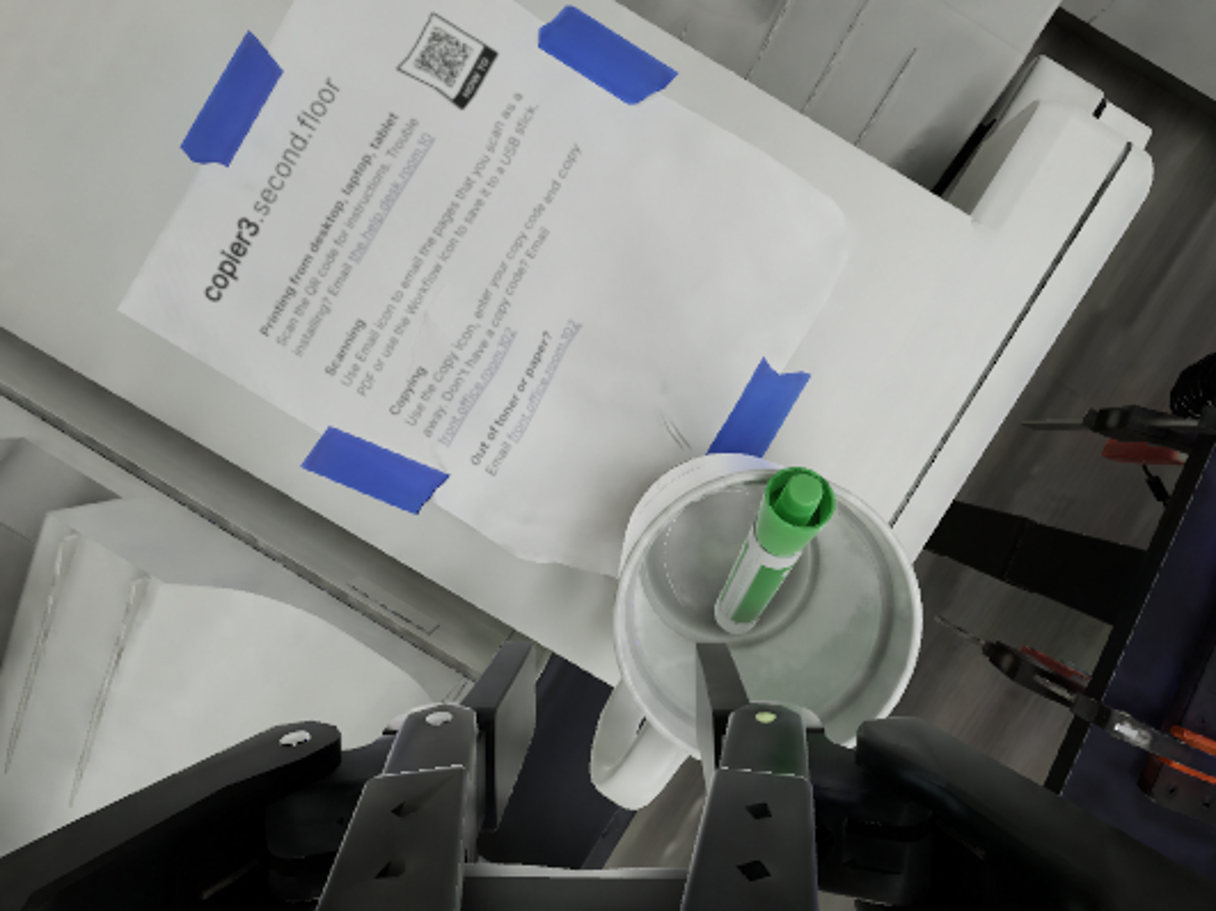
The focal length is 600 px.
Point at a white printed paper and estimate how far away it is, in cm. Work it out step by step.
Location: (608, 300)
Edges: (207, 98), (773, 438)
Size in pixels = sqrt((773 - 207)^2 + (438 - 98)^2) = 660 px
Actual size: about 30.5 cm
Depth = focal length * actual size / size in pixels = 600 * 30.5 / 660 = 27.7 cm
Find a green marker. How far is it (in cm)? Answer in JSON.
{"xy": [738, 619], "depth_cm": 23.4}
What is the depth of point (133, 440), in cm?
28.9
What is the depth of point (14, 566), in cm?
24.4
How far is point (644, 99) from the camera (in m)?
0.275
